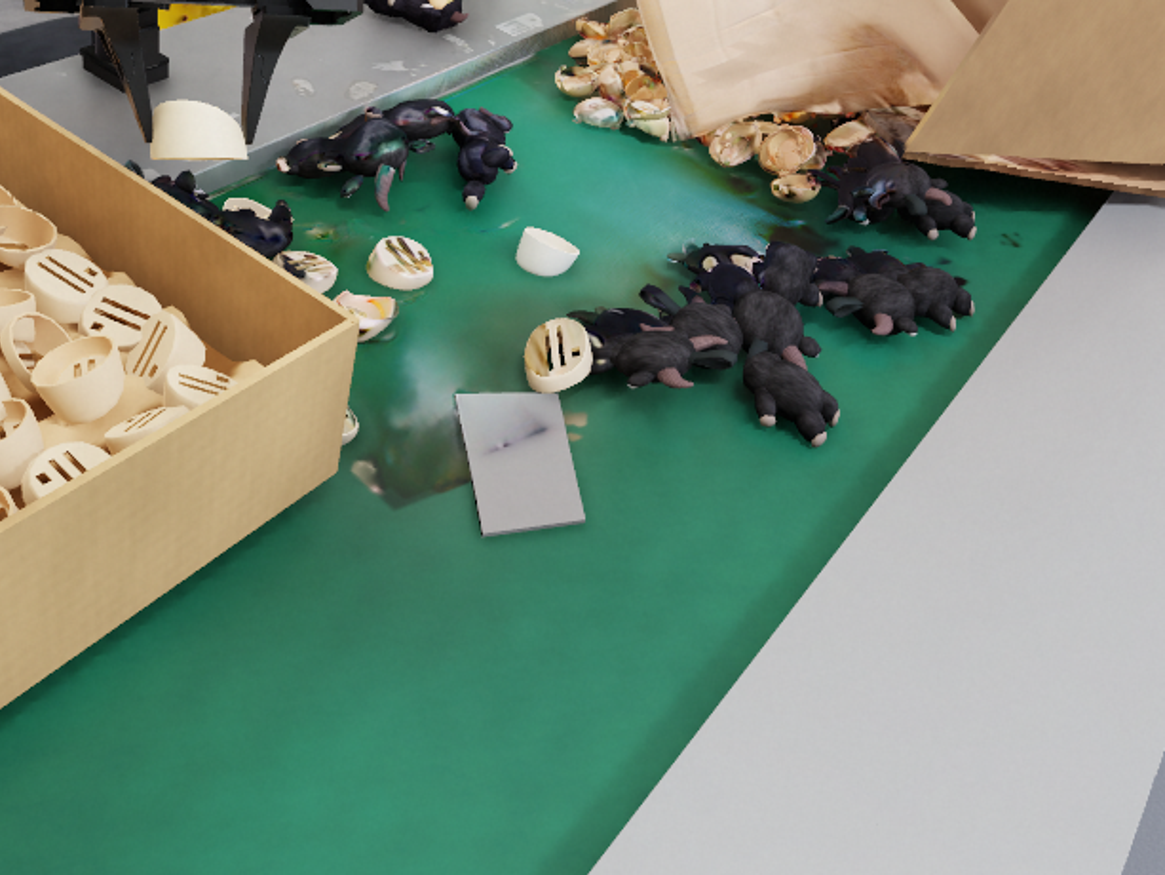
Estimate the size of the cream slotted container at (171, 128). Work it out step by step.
Physical span ≈ 4.9 cm
Edge pixels: (153, 130), (240, 130)
Span in pixels = 240 - 153 = 87 px
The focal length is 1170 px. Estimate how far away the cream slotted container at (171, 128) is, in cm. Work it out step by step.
Distance = focal length × physical span / span in pixels = 1170 × 4.9 / 87 = 65.9 cm
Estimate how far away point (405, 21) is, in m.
1.40
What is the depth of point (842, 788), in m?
0.71
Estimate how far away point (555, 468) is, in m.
0.90
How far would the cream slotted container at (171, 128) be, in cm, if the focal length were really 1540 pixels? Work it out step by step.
Distance = focal length × physical span / span in pixels = 1540 × 4.9 / 87 = 86.7 cm
